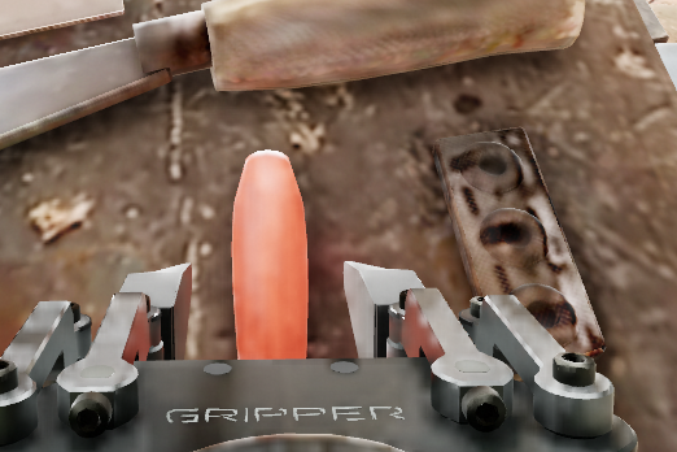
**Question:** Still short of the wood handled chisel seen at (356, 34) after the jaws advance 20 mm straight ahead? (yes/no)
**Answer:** Yes.

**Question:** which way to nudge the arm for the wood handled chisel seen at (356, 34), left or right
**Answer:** right

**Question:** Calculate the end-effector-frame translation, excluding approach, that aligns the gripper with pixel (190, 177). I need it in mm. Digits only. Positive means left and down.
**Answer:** 24, -15

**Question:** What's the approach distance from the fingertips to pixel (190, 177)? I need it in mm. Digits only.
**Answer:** 51

